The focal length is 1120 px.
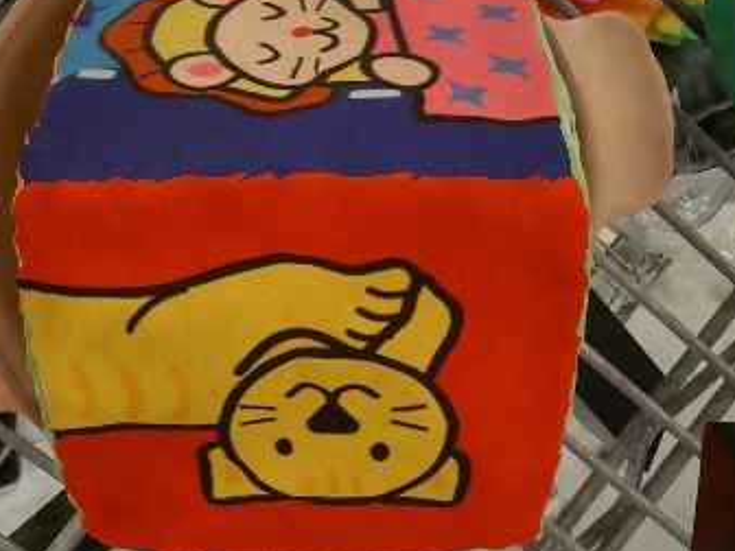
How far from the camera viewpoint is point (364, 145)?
0.150 metres

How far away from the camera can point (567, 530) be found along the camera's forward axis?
12.39 inches

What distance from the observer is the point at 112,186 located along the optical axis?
0.146 metres

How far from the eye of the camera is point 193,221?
0.149 metres

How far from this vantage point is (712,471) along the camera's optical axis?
120 millimetres

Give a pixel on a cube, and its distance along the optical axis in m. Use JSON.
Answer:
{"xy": [309, 162], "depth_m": 0.147}

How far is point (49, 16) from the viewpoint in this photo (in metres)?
0.207

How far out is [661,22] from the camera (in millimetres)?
710

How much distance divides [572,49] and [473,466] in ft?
0.282

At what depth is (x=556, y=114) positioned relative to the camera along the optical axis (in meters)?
0.159

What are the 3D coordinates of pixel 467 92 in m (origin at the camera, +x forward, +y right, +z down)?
(0.160, 0.014, -0.026)

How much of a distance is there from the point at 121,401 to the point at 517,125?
70mm

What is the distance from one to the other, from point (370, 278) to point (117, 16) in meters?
0.063

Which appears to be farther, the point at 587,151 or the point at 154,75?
the point at 587,151

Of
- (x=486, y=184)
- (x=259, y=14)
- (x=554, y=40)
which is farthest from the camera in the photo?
(x=554, y=40)

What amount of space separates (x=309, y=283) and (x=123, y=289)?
2.6cm

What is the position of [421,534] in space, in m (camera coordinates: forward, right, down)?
(0.185, 0.009, 0.043)

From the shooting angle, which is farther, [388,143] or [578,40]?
[578,40]
